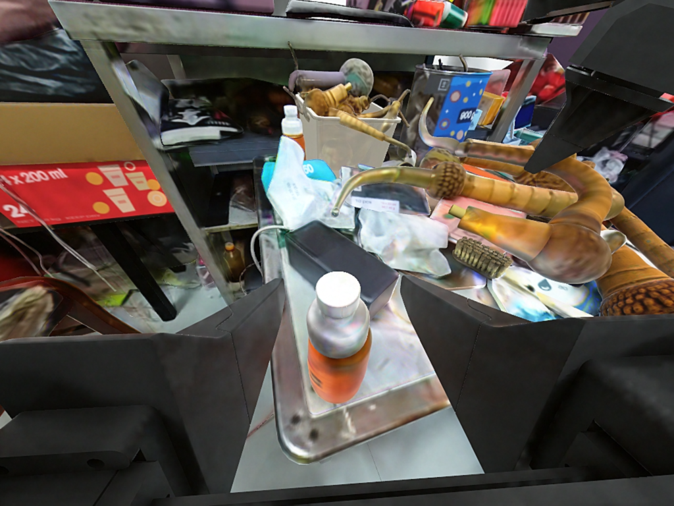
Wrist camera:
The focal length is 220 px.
How far is the small brush located at column 471, row 255 from where the picture was taken? Roughly is fine.
28 cm
is the surface at column 96, row 465 more distant from the lens than the surface at column 326, row 408
No
Which is closer: the surface at column 434, row 373, the surface at column 469, row 53?
The surface at column 434, row 373
Is the surface at column 197, row 362 in front of the surface at column 152, row 176, as seen from the camera?
Yes
What distance is the surface at column 114, row 2 from the camera at? Roughly is fine.
36 cm
What's the spatial distance between the surface at column 326, row 408 and the small brush located at column 471, row 255? Roughly is fine.
24 cm
How far is the surface at column 434, row 373 from the surface at column 152, row 176? Roughly is fine.
78 cm
